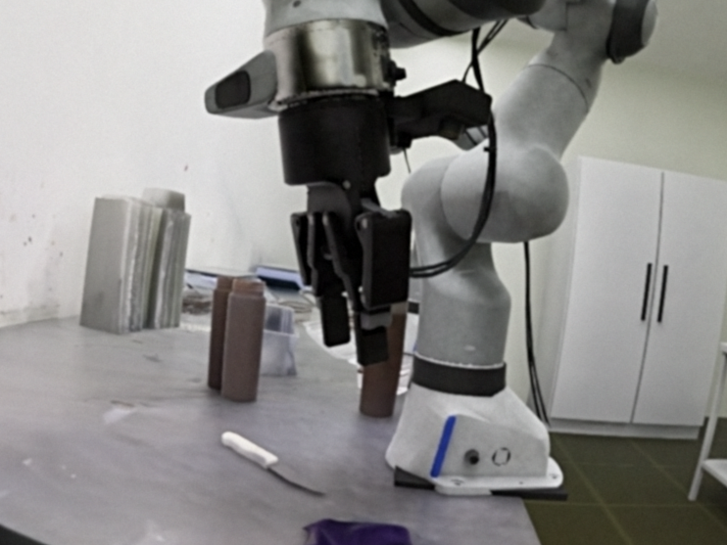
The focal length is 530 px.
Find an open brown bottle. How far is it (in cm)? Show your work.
Position in the image: (237, 385)
Opposite edges: (238, 403), (249, 280)
Apparent size = √((249 - 238)² + (403 - 280)²) = 123 px
Real size ≈ 19.1 cm
Distance = focal length × real size / apparent size = 530 × 19.1 / 123 = 82.3 cm
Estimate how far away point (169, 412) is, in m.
0.710
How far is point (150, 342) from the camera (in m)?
1.138
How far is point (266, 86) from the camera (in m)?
0.331
